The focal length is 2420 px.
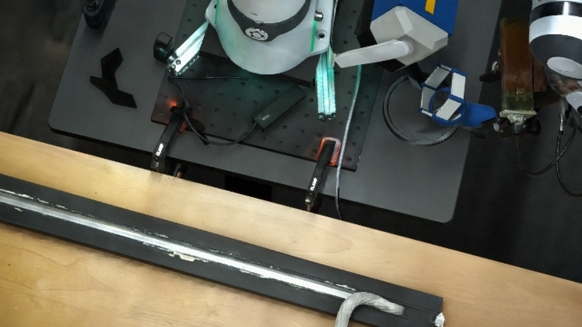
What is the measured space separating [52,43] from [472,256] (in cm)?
119.4

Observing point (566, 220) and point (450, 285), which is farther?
point (566, 220)

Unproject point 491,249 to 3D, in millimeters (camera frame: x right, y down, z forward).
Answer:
(349, 150, 4212)

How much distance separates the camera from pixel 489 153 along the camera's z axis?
4281 mm

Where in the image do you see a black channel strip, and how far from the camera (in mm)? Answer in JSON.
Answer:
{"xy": [48, 217], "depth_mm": 3406}

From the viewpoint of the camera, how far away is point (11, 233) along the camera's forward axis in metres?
3.415

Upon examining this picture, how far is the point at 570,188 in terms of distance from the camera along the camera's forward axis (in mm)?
4261

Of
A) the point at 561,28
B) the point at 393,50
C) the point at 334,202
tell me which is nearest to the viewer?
the point at 561,28

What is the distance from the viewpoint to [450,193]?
3445 millimetres

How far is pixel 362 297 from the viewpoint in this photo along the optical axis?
10.999 feet

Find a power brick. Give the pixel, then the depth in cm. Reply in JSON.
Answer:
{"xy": [286, 97], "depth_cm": 347.1}

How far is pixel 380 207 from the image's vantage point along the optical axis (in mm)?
3434

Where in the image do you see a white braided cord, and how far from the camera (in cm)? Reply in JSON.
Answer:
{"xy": [392, 308], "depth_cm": 336.3}

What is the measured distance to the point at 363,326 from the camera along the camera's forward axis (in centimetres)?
337.8

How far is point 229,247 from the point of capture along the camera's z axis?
339.7 centimetres

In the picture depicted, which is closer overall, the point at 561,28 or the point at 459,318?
the point at 561,28

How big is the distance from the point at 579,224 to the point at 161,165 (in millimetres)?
1043

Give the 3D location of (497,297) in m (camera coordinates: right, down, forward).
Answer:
(0.290, 0.189, 3.400)

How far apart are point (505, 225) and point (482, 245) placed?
0.056 meters

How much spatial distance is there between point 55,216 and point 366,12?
52.6cm
